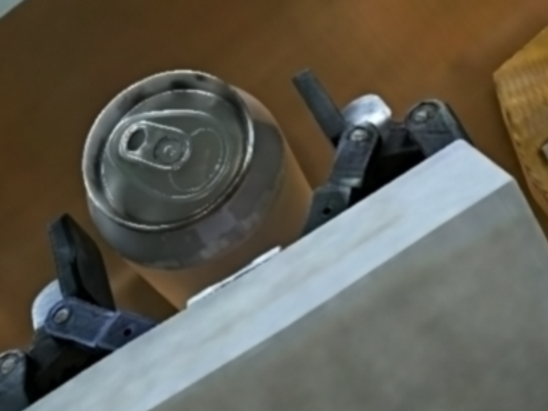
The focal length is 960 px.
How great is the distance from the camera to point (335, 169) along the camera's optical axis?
0.267 m

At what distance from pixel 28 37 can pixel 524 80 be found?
18.4 centimetres

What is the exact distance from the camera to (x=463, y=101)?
408 mm

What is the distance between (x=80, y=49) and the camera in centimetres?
35.9

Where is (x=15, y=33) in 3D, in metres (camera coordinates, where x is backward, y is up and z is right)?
(-0.333, 0.059, -0.089)

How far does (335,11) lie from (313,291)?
0.299 metres

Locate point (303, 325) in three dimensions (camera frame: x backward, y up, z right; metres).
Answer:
(-0.125, -0.015, 0.004)

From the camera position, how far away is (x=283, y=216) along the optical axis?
0.305m

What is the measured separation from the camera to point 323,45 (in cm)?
41.4

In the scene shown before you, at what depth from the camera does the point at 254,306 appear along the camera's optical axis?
0.134 meters

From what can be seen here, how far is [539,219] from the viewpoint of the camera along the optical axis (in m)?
0.377

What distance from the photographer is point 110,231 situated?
0.297 metres

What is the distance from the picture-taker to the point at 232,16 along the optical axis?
1.290 ft

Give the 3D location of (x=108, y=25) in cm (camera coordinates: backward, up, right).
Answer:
(-35.8, 6.7, -6.2)
